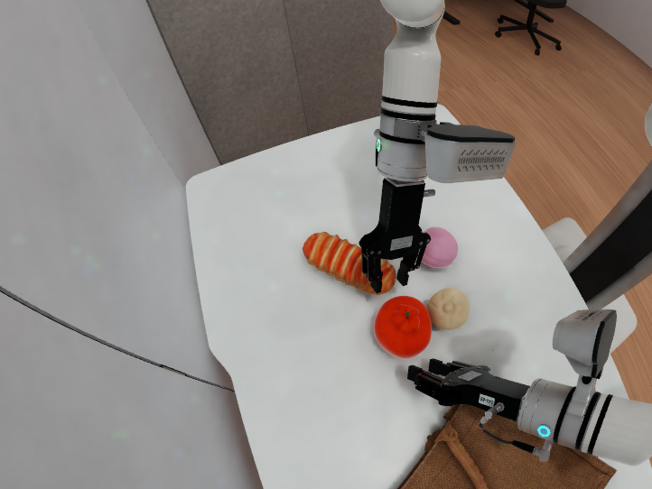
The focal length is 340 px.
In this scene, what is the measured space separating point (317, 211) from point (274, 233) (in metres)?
0.082

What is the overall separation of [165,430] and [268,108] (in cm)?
109.2

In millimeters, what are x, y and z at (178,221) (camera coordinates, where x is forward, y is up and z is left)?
(554, 40, 257)

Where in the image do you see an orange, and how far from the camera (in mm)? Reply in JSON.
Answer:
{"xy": [403, 336], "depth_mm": 404}

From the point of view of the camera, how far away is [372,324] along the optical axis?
481mm

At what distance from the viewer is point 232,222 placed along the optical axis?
0.596 meters

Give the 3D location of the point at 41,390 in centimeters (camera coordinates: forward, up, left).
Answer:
(14.5, -9.0, 17.6)

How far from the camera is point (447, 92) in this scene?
6.103 feet

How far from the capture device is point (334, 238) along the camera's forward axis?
1.708ft

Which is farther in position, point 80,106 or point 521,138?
point 521,138

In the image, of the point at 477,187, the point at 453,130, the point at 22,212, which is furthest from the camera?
the point at 477,187

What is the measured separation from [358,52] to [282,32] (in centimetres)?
31.9

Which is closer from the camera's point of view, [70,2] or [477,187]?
[70,2]

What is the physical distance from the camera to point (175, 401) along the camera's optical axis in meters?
0.319

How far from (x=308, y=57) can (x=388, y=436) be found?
1149 millimetres

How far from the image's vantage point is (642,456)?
0.488 ft

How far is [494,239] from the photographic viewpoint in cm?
52.9

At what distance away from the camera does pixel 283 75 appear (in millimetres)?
1079
